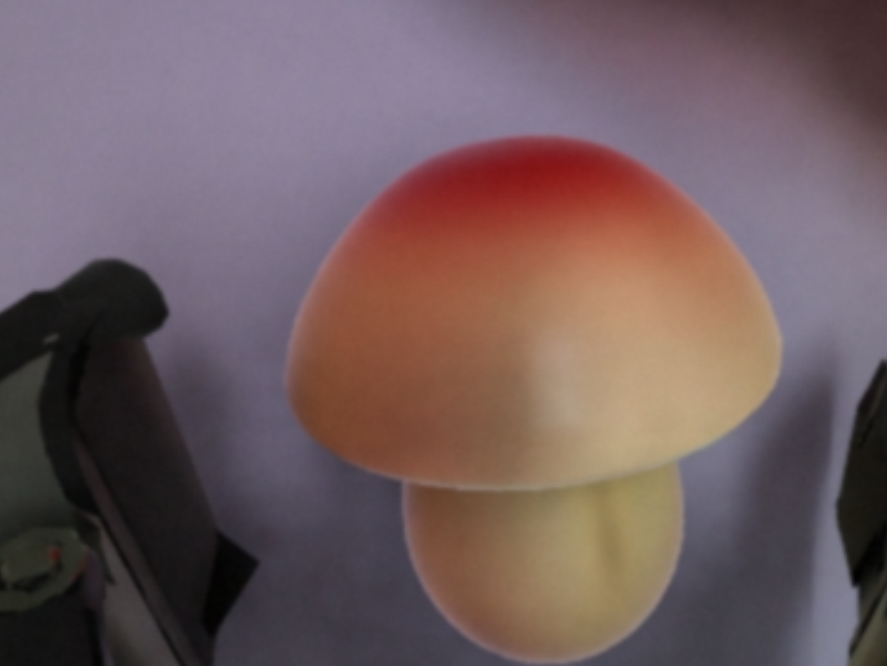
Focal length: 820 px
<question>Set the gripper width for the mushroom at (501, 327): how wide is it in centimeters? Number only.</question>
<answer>4.9</answer>
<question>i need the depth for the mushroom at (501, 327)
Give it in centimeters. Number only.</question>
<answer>8.6</answer>
